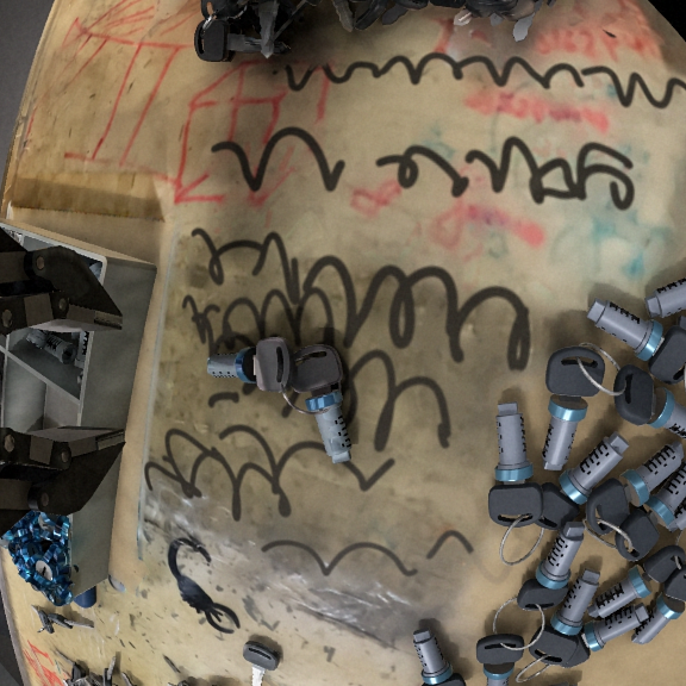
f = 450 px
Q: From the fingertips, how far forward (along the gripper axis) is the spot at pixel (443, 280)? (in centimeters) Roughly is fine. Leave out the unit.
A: 4
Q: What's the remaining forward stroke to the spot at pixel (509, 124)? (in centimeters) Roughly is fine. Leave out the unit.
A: 2
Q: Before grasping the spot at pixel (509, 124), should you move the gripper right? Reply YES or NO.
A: YES
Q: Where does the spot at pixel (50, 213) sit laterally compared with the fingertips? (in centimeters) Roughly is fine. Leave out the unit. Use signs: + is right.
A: -12
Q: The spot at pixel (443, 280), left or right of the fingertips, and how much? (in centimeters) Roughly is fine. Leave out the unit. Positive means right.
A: 14
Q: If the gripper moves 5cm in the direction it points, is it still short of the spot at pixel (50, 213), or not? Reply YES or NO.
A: YES
